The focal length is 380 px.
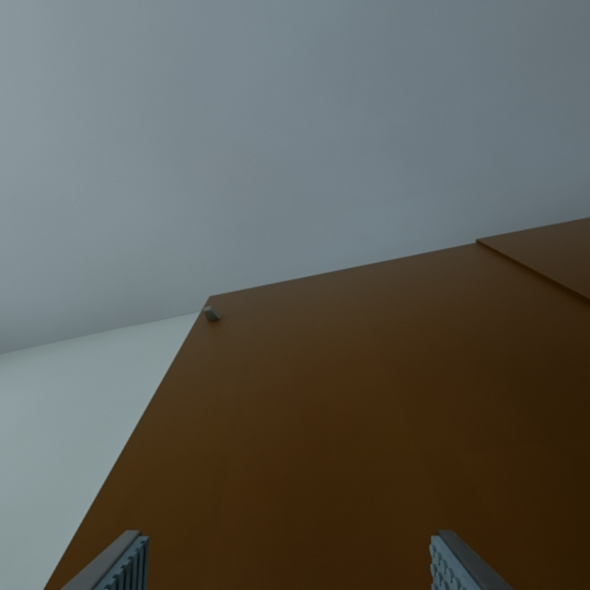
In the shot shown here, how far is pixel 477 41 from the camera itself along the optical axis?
1214 millimetres

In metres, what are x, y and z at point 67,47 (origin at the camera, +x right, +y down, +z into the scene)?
(-0.726, -0.789, 1.221)

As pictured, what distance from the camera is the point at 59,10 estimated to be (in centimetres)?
118.5

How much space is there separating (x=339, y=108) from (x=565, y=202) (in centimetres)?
89.4

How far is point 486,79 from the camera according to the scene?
4.109 ft

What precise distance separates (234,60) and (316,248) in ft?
2.230

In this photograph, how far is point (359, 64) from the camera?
123.8cm

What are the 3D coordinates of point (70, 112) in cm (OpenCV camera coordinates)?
(-75.5, -61.6, 128.9)

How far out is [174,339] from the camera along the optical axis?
1.349 meters

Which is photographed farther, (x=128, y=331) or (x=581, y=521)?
(x=128, y=331)

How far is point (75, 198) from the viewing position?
4.571 feet

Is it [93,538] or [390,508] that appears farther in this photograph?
[93,538]

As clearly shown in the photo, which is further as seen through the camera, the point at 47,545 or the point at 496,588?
the point at 47,545

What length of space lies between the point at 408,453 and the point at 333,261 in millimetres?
1250

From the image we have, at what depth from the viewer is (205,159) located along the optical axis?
134.4cm

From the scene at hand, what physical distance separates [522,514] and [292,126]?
1.307 metres

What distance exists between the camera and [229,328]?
0.503 metres
